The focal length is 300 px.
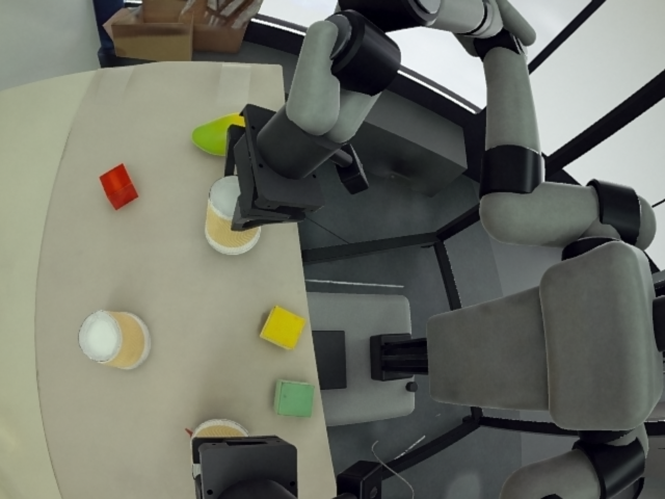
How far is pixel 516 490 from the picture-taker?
0.694ft

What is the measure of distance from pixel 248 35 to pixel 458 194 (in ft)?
4.737

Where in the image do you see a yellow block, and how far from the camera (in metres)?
[273, 331], 0.331 metres

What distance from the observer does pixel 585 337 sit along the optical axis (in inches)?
8.74

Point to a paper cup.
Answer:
[117,333]

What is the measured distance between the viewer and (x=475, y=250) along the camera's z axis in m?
1.595

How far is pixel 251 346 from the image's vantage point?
35.2 cm

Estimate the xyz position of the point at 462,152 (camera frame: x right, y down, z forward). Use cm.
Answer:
(64.6, -48.2, 135.7)

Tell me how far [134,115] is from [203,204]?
0.717ft

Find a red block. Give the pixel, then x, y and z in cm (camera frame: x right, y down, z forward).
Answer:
(121, 182), at (-27.5, -8.7, 32.2)

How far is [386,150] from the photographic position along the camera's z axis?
1.338 meters

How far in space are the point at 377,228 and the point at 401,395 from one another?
29.98 inches

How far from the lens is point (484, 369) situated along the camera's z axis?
387 mm

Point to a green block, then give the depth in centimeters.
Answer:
(288, 400), 30.9 centimeters

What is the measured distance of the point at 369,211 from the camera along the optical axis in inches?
56.55

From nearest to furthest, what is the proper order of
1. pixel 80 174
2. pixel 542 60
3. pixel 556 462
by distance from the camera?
pixel 556 462 < pixel 80 174 < pixel 542 60

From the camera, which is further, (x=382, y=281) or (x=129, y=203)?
(x=382, y=281)

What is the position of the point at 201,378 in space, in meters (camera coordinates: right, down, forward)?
(-0.158, 0.155, 0.318)

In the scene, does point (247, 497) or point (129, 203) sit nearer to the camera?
point (247, 497)

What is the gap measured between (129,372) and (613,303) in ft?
1.740

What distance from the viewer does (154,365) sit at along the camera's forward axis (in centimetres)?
30.4
